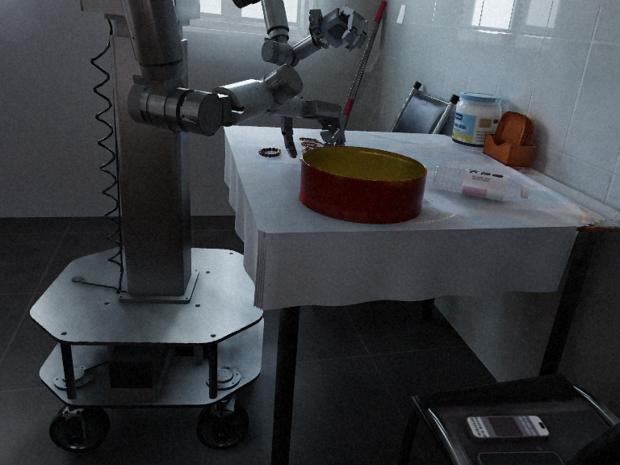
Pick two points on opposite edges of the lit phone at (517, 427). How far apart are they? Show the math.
Real size ≈ 15.8 cm
Endpoints: (467, 429), (546, 427)
Apparent size = √((546 − 467)² + (429 − 427)²) = 79 px
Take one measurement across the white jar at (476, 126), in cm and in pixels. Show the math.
Real size ≈ 15.3 cm
Endpoints: (473, 150), (479, 104)
Apparent size = √((479 − 473)² + (150 − 104)²) = 46 px
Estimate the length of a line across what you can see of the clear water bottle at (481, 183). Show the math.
Real size ≈ 21.2 cm
Endpoints: (433, 175), (522, 191)
Apparent size = √((522 − 433)² + (191 − 175)²) = 90 px
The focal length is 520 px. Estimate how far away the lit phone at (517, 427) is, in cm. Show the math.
Depth = focal length × real size / apparent size = 520 × 15.8 / 79 = 104.0 cm
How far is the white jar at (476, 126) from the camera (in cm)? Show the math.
Depth = focal length × real size / apparent size = 520 × 15.3 / 46 = 173.0 cm
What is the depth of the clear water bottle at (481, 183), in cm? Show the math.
Depth = focal length × real size / apparent size = 520 × 21.2 / 90 = 122.5 cm
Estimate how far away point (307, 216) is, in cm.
102.6
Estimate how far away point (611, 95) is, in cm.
132.7
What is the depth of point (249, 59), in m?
2.719
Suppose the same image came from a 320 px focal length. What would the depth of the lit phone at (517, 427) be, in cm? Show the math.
Depth = focal length × real size / apparent size = 320 × 15.8 / 79 = 64.0 cm
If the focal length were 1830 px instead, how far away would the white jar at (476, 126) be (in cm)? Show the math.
Depth = focal length × real size / apparent size = 1830 × 15.3 / 46 = 608.7 cm
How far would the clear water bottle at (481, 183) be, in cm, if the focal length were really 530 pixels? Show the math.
Depth = focal length × real size / apparent size = 530 × 21.2 / 90 = 124.8 cm
